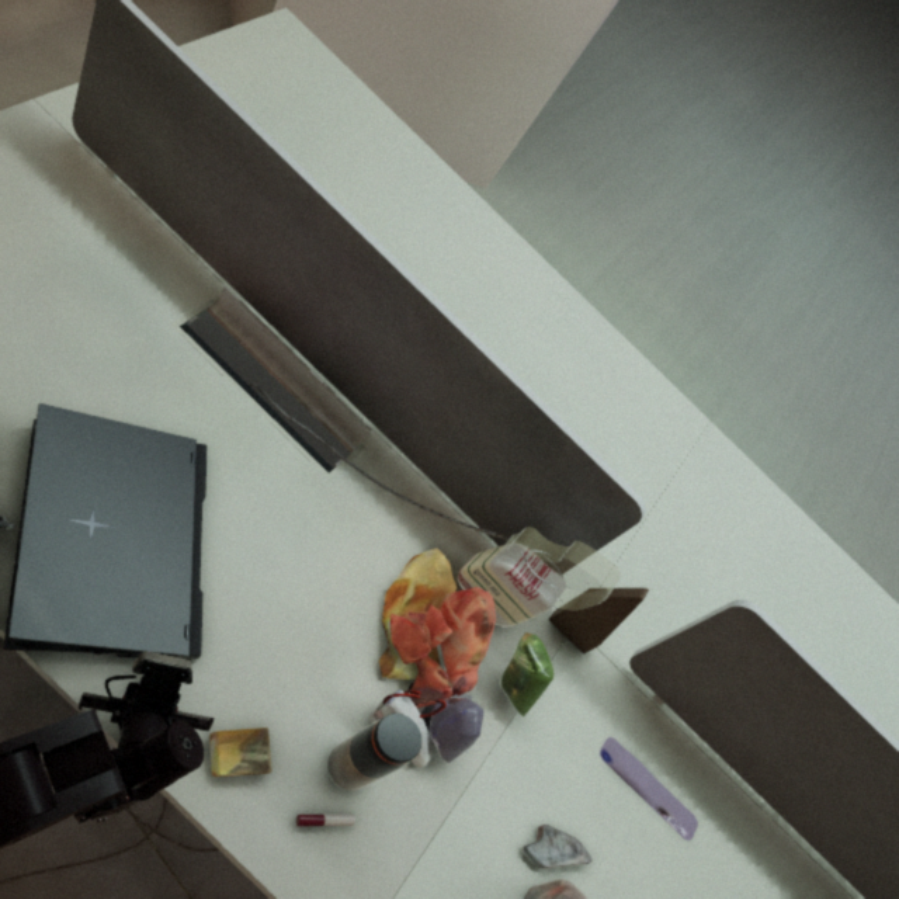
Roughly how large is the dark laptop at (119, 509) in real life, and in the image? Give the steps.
True size ~ 35.6 cm
Endpoints: (101, 654), (131, 424)
Size in pixels = sqrt((131 - 101)**2 + (654 - 424)**2) = 232 px
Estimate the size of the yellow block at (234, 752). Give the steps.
True size ~ 8.3 cm
Endpoints: (210, 754), (271, 750)
Size in pixels = sqrt((271 - 210)**2 + (754 - 750)**2) = 61 px
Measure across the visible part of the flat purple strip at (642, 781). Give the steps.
True size ~ 22.0 cm
Endpoints: (604, 744), (695, 832)
Size in pixels = sqrt((695 - 604)**2 + (832 - 744)**2) = 127 px
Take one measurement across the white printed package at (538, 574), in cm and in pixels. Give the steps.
True size ~ 14.1 cm
Endpoints: (527, 526), (547, 610)
Size in pixels = sqrt((547 - 527)**2 + (610 - 526)**2) = 86 px
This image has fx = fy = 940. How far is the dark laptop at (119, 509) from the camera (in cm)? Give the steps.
Distance from the camera = focal length * true size / size in pixels = 940 * 35.6 / 232 = 144.2 cm
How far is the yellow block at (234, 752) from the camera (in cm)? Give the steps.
Distance from the camera = focal length * true size / size in pixels = 940 * 8.3 / 61 = 127.9 cm
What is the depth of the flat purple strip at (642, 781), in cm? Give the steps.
Distance from the camera = focal length * true size / size in pixels = 940 * 22.0 / 127 = 162.8 cm
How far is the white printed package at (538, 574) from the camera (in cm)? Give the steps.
Distance from the camera = focal length * true size / size in pixels = 940 * 14.1 / 86 = 154.1 cm
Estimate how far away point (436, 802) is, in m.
1.44
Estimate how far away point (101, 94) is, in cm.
161.5
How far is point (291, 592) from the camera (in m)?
1.50
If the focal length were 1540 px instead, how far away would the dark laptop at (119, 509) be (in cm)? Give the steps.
Distance from the camera = focal length * true size / size in pixels = 1540 * 35.6 / 232 = 236.3 cm
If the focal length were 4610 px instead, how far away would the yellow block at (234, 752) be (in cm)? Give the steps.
Distance from the camera = focal length * true size / size in pixels = 4610 * 8.3 / 61 = 627.3 cm
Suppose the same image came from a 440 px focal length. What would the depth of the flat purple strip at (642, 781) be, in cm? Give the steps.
Distance from the camera = focal length * true size / size in pixels = 440 * 22.0 / 127 = 76.2 cm
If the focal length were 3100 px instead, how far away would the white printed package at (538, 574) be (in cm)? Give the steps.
Distance from the camera = focal length * true size / size in pixels = 3100 * 14.1 / 86 = 508.3 cm
